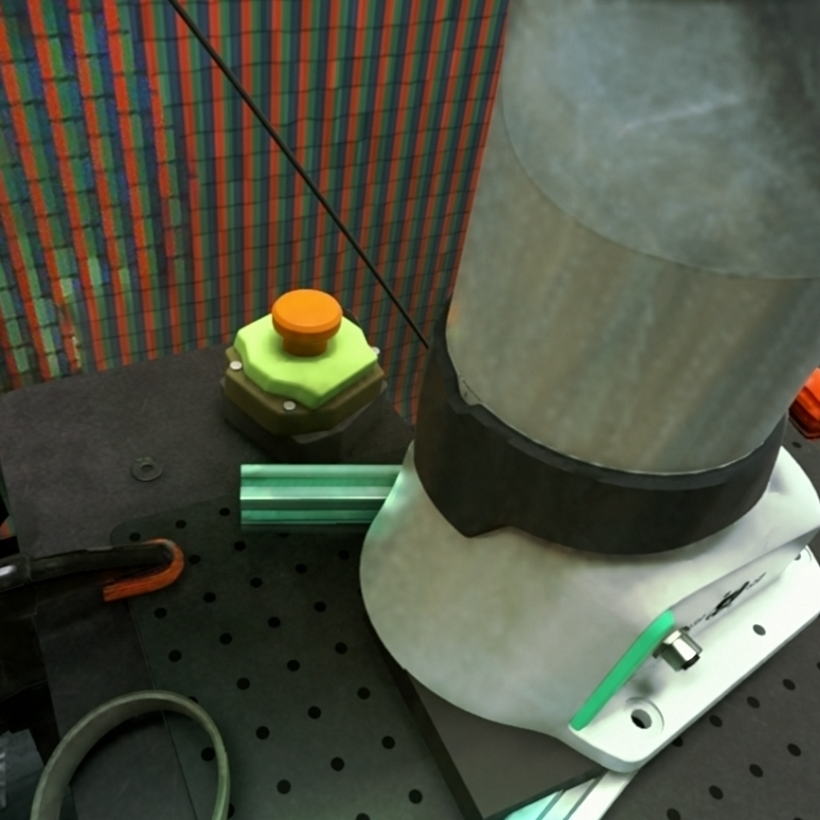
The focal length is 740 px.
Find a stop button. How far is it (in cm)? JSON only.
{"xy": [281, 383], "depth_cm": 42.7}
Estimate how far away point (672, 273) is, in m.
0.167
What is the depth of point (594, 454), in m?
0.210
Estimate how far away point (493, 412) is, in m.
0.225
